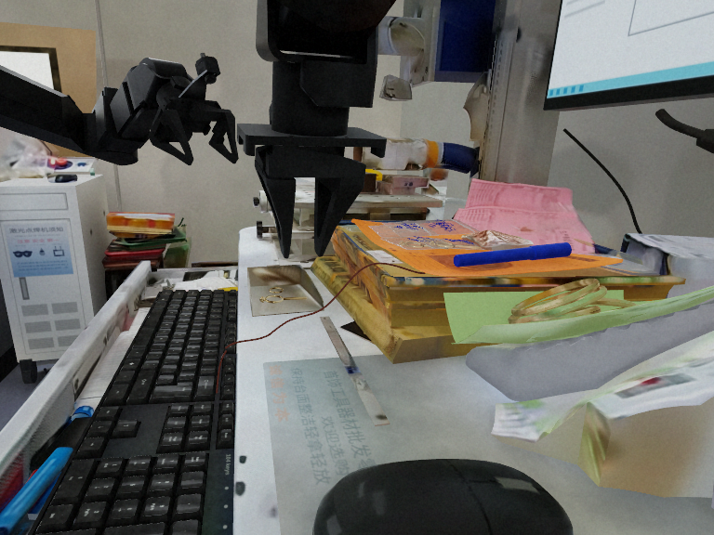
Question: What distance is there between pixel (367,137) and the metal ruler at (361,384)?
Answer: It comes to 17.7 cm.

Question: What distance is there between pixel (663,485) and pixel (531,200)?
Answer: It comes to 46.1 cm.

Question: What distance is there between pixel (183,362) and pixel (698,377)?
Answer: It comes to 38.6 cm.

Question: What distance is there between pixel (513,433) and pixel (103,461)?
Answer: It comes to 26.6 cm.

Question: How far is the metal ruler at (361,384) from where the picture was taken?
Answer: Roughly 30.2 cm.

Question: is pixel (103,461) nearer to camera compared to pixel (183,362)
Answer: yep

